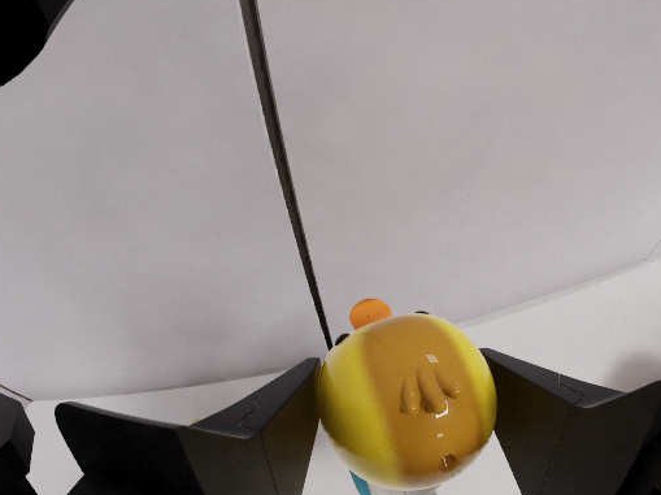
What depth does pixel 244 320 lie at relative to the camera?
193mm

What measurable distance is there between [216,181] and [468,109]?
0.099m

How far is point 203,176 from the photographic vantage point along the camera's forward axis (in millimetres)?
113

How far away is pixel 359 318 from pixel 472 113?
89mm

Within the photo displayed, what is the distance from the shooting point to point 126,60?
0.241 feet

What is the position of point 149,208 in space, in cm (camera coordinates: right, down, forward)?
(-7.3, -1.7, 11.7)

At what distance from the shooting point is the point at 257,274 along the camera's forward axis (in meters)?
0.163

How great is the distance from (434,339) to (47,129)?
0.139 metres

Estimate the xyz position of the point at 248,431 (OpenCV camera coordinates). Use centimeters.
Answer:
(-1.6, 3.4, 5.2)

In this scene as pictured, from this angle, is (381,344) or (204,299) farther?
(204,299)

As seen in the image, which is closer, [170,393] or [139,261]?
[139,261]

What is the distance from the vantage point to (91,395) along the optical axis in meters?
0.255

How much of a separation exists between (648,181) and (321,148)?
246 mm

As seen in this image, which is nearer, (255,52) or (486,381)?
(486,381)

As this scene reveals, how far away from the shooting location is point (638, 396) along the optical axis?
3.0cm

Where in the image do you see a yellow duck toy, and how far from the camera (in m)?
(418, 399), 0.059 m

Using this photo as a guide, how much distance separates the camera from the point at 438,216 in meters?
0.155

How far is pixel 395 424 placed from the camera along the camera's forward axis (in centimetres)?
5.9
